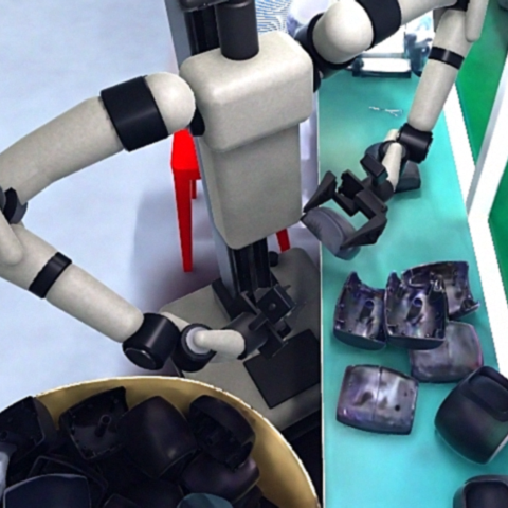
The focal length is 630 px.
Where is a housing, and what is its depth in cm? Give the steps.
Position in the image: (171, 437)
Edge pixels: (136, 404), (175, 462)
Size in the image = sqrt((175 - 136)**2 + (462 - 404)**2) = 70 px
Actual size ~ 12.1 cm
Distance = focal length * actual size / size in the image = 630 * 12.1 / 70 = 108.9 cm
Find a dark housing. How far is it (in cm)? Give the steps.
Position in the image: (373, 407)
Edge pixels: (339, 391), (415, 406)
Size in the image = sqrt((415 - 339)**2 + (406 - 391)**2) = 77 px
Actual size ~ 12.0 cm
Distance = focal length * actual size / size in the image = 630 * 12.0 / 77 = 98.2 cm
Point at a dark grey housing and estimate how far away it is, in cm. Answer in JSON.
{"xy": [330, 234], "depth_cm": 105.8}
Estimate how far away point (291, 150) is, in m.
1.13
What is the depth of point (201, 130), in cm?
97.5
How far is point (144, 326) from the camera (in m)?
0.86
